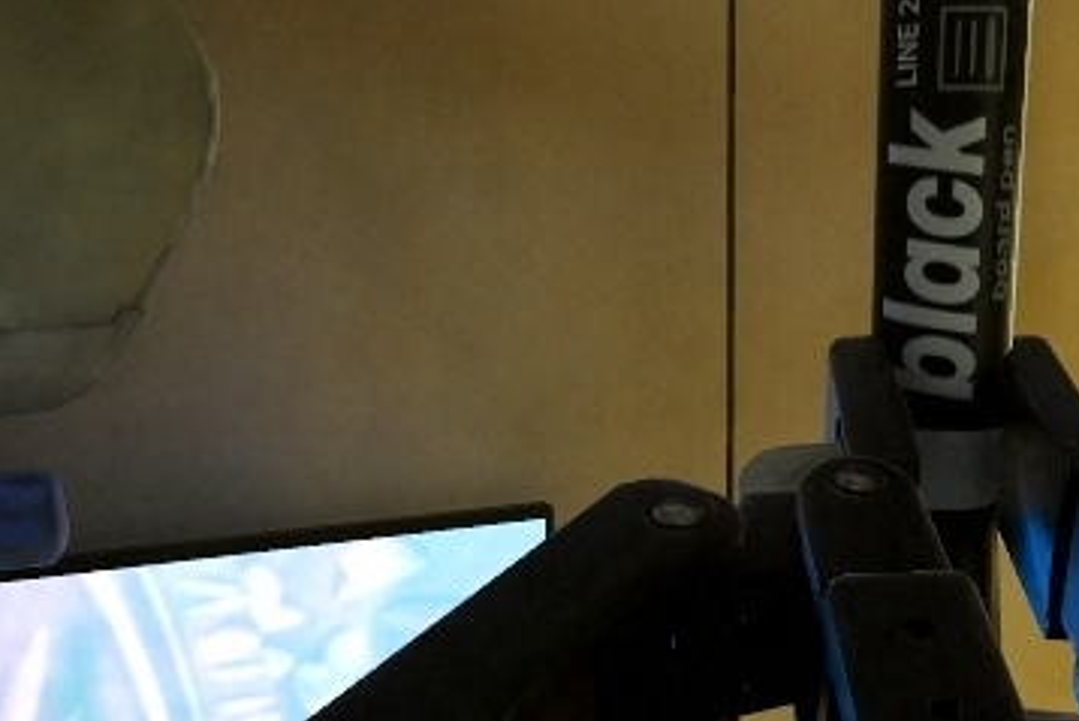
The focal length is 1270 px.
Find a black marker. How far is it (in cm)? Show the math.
Location: (962, 239)
Edges: (877, 138), (1024, 147)
Size in pixels = sqrt((1024 - 877)^2 + (147 - 138)^2) = 147 px
True size: about 1.7 cm
Depth = focal length * true size / size in pixels = 1270 * 1.7 / 147 = 14.7 cm
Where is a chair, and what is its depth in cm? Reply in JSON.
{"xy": [91, 119], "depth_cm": 91.2}
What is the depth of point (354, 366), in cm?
121.4
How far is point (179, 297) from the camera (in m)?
1.137
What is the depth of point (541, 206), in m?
1.279
